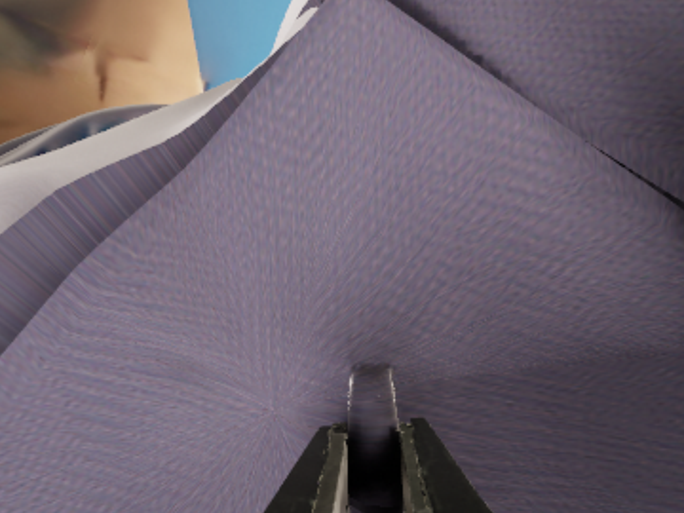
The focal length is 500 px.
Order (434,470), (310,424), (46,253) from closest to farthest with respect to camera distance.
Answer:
(434,470) → (310,424) → (46,253)

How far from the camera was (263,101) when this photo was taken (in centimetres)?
12.6

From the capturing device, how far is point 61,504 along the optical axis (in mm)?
116

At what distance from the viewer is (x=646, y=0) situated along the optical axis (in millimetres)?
121

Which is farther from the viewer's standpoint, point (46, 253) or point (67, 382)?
point (46, 253)

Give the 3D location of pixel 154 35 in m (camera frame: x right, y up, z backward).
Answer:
(-0.648, 0.771, -1.791)

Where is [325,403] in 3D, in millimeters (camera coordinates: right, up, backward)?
(-3, -31, -105)

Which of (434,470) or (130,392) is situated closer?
(434,470)

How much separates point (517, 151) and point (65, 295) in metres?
0.112

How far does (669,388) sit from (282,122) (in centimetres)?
11.1

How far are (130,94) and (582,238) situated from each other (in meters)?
1.837

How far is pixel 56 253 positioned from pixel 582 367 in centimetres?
13.9

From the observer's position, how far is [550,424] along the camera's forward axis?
112mm

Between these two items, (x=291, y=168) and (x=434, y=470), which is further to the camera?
(x=291, y=168)

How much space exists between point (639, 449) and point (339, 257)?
83 millimetres

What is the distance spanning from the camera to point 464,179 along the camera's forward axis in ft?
0.377

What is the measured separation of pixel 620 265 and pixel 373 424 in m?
0.068

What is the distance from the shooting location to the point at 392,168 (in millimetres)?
117

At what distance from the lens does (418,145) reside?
11.7 cm

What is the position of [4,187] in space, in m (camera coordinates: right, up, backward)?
(-0.100, 0.021, -0.154)

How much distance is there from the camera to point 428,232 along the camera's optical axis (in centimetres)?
11.4

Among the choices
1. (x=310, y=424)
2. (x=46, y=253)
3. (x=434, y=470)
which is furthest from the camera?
(x=46, y=253)

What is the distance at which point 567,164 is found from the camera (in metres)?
0.113
